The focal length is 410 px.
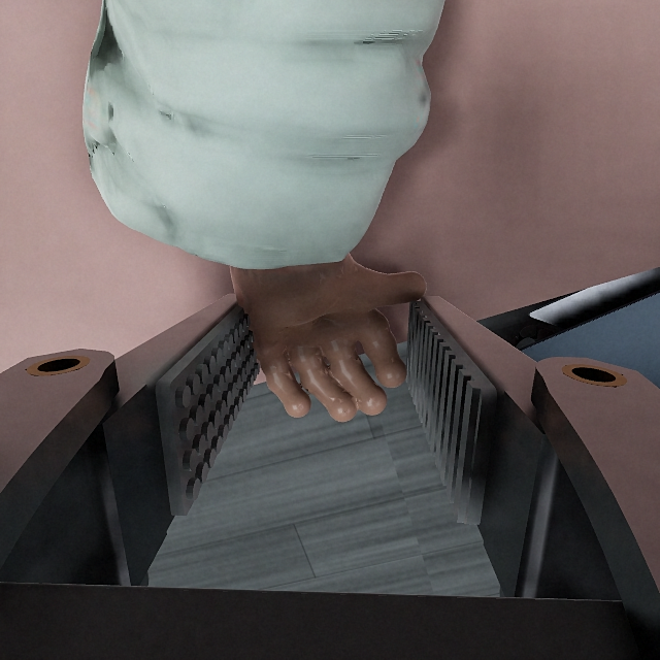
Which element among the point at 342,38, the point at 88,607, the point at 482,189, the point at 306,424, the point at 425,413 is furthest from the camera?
the point at 306,424

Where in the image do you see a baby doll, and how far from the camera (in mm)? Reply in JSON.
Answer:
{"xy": [278, 113], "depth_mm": 61}

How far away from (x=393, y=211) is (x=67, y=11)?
0.09m

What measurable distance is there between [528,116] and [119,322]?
0.12m

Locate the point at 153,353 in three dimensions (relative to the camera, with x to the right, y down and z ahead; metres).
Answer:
(-0.027, 0.004, 0.063)

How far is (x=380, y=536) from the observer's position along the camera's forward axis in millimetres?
1047

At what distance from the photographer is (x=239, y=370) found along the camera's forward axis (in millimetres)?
90

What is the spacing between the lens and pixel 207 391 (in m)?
0.07

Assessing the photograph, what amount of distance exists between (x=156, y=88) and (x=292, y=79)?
0.02 meters

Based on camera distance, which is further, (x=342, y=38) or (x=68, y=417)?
(x=342, y=38)

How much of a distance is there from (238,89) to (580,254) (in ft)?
0.31

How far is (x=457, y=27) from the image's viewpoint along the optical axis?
0.309 feet

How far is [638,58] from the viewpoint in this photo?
9.5cm

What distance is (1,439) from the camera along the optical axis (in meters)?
0.03

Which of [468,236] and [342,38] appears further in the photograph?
[468,236]

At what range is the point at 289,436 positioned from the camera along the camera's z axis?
974 millimetres

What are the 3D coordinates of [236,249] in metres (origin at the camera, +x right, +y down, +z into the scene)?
(-0.018, -0.016, 0.078)

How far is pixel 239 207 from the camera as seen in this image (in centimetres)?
7.0
